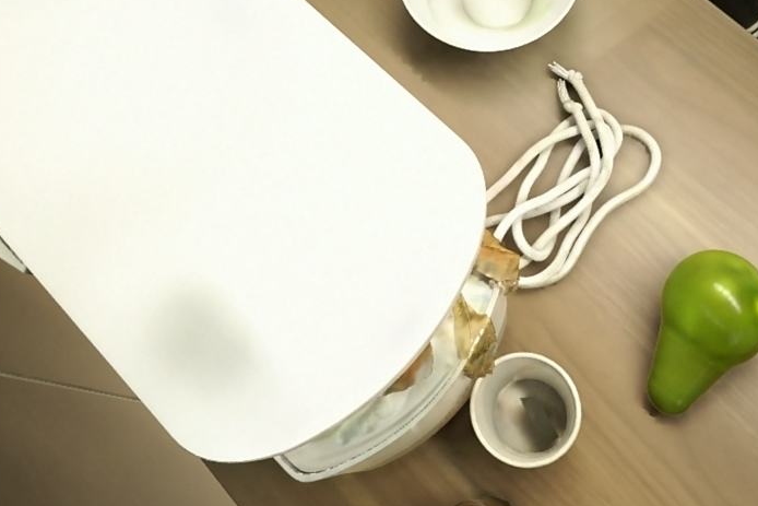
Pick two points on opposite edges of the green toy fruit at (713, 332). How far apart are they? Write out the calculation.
Real size ≈ 8.4 cm
Endpoints: (703, 394), (727, 251)
Apparent size = sqrt((727 - 703)^2 + (394 - 251)^2) = 145 px
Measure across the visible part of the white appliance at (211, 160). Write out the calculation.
Real size ≈ 14.4 cm
Endpoints: (63, 310), (340, 32)
Apparent size = sqrt((340 - 63)^2 + (310 - 32)^2) = 392 px
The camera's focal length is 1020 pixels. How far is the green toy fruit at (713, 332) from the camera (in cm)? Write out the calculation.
Depth = focal length * real size / apparent size = 1020 * 8.4 / 145 = 59.1 cm
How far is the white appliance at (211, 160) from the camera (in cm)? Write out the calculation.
Depth = focal length * real size / apparent size = 1020 * 14.4 / 392 = 37.5 cm
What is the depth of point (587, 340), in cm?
63.7
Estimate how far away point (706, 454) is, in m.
0.605
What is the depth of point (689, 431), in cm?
61.1
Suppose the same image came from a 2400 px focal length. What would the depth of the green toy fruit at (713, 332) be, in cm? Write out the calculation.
Depth = focal length * real size / apparent size = 2400 * 8.4 / 145 = 139.0 cm
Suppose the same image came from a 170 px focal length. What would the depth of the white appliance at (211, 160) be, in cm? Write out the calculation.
Depth = focal length * real size / apparent size = 170 * 14.4 / 392 = 6.2 cm
